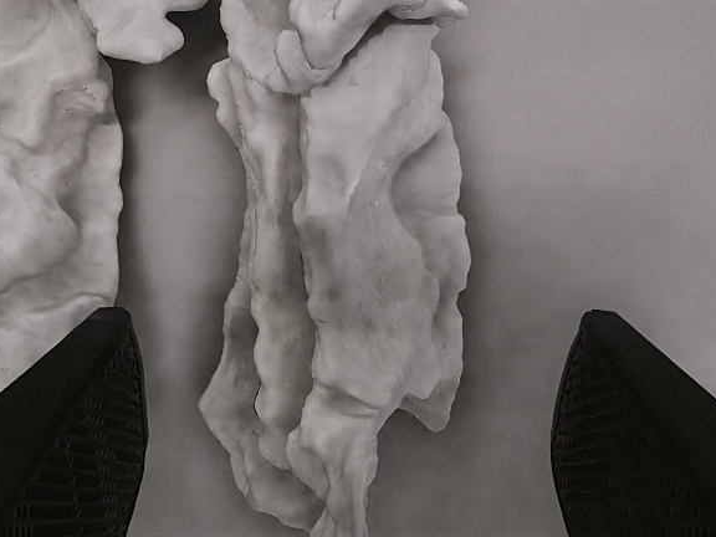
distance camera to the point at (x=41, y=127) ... 12.9 centimeters
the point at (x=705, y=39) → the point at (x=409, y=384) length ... 7.0 centimeters
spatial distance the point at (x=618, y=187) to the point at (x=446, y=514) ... 6.7 centimeters
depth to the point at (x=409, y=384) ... 13.2 centimeters
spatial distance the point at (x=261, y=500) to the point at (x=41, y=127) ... 6.7 centimeters
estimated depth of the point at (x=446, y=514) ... 16.9 centimeters
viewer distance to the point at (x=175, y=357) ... 15.8 centimeters
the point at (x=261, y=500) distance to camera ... 14.9 centimeters
